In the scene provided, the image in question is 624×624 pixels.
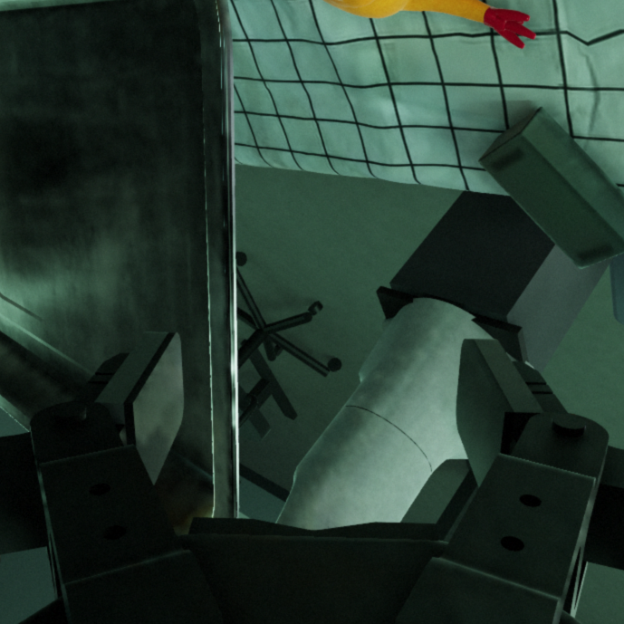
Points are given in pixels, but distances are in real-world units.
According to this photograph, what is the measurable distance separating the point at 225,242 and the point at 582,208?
1.204 feet

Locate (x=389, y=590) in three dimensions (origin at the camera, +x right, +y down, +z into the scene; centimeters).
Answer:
(0.9, 3.0, 7.6)

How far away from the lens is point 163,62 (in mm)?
201

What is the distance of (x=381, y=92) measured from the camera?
0.554 m

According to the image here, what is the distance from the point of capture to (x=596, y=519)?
0.106 metres

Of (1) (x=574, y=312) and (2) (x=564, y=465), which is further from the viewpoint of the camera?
(1) (x=574, y=312)

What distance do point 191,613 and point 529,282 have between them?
2.222 feet

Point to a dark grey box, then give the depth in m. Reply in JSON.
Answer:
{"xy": [577, 201], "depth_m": 0.468}

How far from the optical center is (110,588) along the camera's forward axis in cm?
6.4

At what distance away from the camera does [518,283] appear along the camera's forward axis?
0.700 m

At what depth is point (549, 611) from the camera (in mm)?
62

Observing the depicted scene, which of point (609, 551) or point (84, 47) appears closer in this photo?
point (609, 551)

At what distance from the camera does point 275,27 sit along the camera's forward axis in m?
0.577

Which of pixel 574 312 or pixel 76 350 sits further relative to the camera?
pixel 574 312

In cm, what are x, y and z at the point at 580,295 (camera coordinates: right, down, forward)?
(31.5, -1.9, 81.8)

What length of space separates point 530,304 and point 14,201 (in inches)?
21.34

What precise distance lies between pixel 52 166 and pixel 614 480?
23.3 centimetres

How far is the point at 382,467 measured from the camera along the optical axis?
0.639 meters
